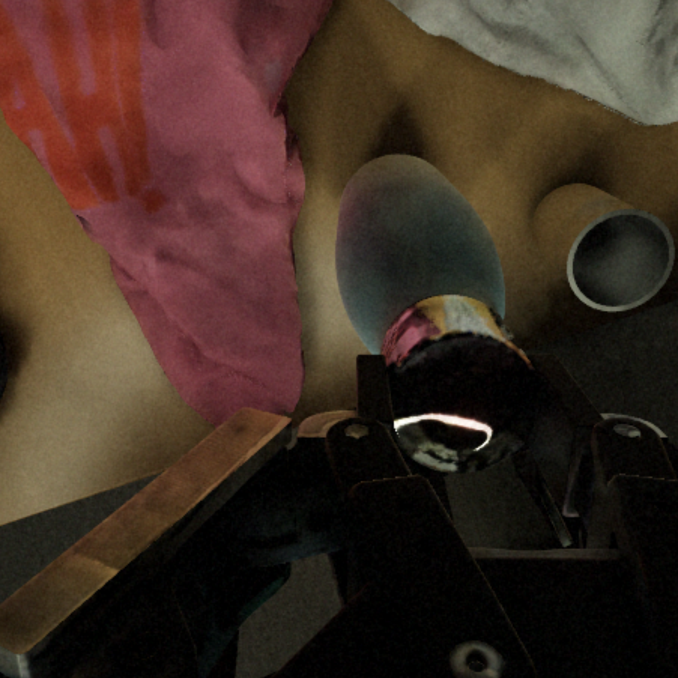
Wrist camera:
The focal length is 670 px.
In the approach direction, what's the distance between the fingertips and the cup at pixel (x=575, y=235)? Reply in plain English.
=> Measured along the approach axis, the fingertips are short of the cup at pixel (x=575, y=235) by 197 millimeters.
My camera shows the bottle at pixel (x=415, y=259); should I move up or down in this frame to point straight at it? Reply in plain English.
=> In the gripper's camera frame, the direction toward the bottle at pixel (x=415, y=259) is up.
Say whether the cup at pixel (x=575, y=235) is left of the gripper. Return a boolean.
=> False
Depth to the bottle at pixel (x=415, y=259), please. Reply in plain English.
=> Seen from the camera, the bottle at pixel (x=415, y=259) lies at a depth of 208 millimeters.
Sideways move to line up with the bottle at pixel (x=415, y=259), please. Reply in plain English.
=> The side-to-side move that centers the gripper on the bottle at pixel (x=415, y=259) is 7 millimeters to the left.
